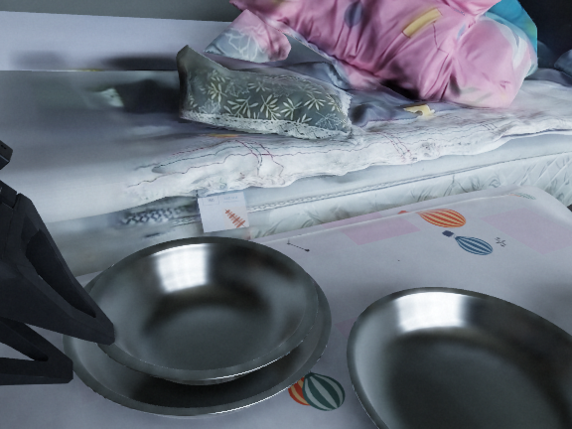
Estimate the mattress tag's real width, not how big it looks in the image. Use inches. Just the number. 2.0
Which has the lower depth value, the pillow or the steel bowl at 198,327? steel bowl
